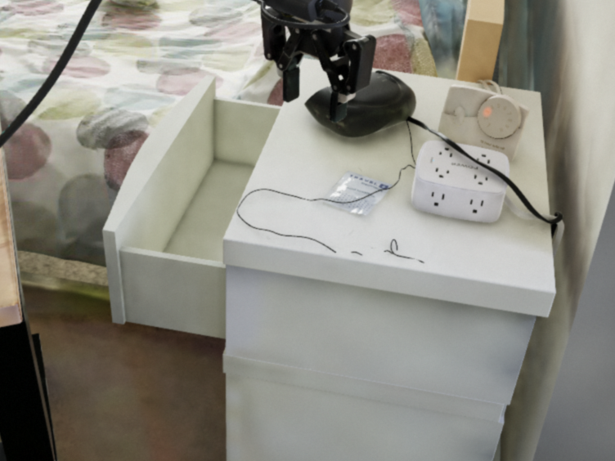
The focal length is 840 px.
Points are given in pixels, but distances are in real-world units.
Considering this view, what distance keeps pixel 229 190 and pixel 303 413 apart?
39.4 centimetres

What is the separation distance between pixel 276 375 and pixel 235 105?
18.25 inches

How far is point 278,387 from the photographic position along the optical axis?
1.050 meters

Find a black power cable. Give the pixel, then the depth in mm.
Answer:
(458, 149), 990 mm

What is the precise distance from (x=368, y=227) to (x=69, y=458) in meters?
0.845

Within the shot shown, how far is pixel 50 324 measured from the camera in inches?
69.29

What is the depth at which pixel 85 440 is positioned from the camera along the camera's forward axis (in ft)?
5.016

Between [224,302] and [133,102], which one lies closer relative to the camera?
[224,302]

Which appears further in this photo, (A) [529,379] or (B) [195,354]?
(B) [195,354]

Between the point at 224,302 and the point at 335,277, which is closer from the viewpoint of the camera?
the point at 335,277

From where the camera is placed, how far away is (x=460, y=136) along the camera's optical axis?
108.5 cm

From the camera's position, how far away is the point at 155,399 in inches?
63.58

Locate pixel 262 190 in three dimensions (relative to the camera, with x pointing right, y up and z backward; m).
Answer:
(-0.053, 0.046, -0.986)

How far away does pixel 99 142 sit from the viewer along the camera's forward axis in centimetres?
156.6

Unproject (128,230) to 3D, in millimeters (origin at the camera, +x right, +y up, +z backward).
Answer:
(-215, 0, -1018)

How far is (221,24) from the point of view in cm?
202.9

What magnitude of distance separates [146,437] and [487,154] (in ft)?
2.882

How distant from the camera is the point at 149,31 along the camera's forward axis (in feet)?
6.454
